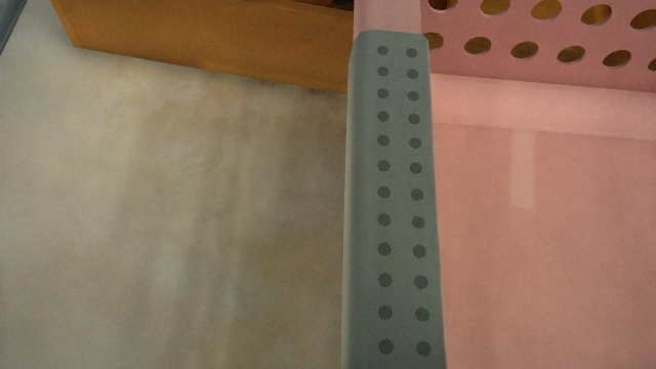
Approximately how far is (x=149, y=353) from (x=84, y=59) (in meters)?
0.137

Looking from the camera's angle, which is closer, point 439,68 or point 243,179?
point 439,68

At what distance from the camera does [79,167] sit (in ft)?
0.745

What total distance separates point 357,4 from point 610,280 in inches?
4.62

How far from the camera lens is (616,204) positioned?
170 mm

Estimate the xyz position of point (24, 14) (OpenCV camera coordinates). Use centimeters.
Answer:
(-14.4, -8.0, 25.7)

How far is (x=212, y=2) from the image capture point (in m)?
0.211

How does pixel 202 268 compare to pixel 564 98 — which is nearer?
pixel 564 98

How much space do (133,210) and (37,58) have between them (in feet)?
0.295

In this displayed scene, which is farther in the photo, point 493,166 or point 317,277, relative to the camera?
point 317,277

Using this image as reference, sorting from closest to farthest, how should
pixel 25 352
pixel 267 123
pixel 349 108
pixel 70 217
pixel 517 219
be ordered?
pixel 349 108
pixel 517 219
pixel 25 352
pixel 70 217
pixel 267 123

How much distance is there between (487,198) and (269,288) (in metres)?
0.093

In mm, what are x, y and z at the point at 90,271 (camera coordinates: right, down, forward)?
(-92, 33, 210)

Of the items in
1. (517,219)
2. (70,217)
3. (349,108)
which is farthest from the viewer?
(70,217)

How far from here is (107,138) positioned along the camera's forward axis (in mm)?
234

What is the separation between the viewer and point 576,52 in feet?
0.699

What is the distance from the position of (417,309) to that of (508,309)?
3.83 inches

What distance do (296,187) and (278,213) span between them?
1.5 cm

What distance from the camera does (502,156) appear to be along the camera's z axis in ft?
0.571

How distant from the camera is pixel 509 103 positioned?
0.179 metres

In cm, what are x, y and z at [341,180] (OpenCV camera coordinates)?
(0.6, -0.2, 23.6)

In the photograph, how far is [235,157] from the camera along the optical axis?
23.6cm

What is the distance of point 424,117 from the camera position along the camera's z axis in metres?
0.077
